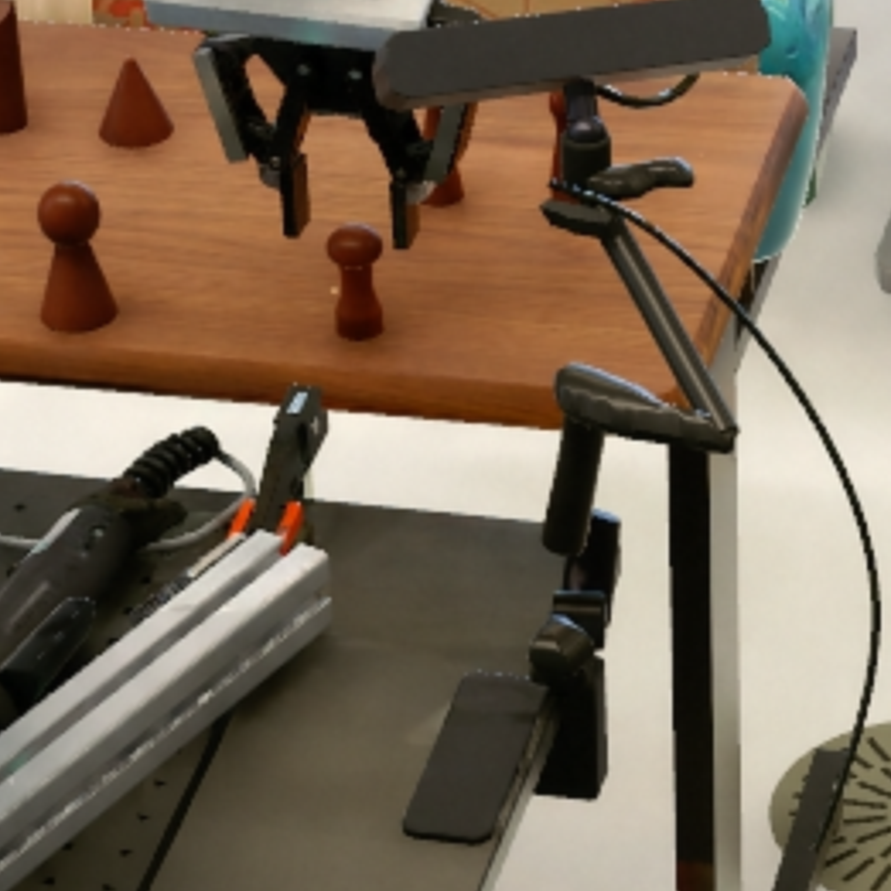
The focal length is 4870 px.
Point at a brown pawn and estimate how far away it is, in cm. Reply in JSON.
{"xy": [69, 227], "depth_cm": 237.9}
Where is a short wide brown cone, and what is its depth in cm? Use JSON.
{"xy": [148, 117], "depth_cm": 256.8}
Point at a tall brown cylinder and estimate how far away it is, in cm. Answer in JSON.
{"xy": [5, 39], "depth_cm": 255.8}
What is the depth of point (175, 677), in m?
2.085
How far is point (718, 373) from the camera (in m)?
2.646
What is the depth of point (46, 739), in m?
2.061
